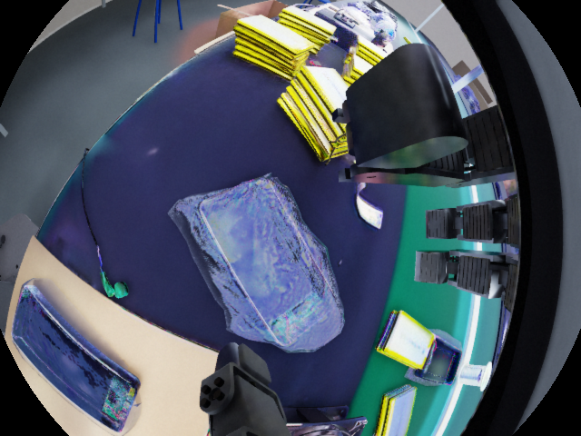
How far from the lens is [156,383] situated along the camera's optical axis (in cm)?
12.7

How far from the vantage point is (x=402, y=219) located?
1.026 ft

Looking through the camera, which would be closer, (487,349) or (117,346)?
(117,346)

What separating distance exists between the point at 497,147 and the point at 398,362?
31.8cm

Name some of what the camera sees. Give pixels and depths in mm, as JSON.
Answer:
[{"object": "battery", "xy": [306, 104], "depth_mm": 234}, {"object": "plastic-wrapped package", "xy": [243, 262], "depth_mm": 177}, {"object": "white scrap", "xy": [370, 217], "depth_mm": 269}]

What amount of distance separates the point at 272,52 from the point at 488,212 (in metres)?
0.320

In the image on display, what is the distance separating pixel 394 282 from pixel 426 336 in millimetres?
105

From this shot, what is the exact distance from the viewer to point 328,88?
218 millimetres

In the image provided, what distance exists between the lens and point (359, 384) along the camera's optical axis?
206mm

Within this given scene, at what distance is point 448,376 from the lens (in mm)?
265

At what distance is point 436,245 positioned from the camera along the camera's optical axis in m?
0.338

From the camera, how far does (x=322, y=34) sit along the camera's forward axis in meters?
0.314

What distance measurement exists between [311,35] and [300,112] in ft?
0.806

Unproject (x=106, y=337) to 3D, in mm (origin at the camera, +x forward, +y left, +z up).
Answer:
(121, 167, -108)

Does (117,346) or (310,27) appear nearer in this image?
(117,346)

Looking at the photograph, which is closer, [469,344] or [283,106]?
[283,106]

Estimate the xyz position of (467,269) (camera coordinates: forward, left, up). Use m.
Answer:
(0.097, -0.108, -0.031)

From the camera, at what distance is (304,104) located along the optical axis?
0.786ft
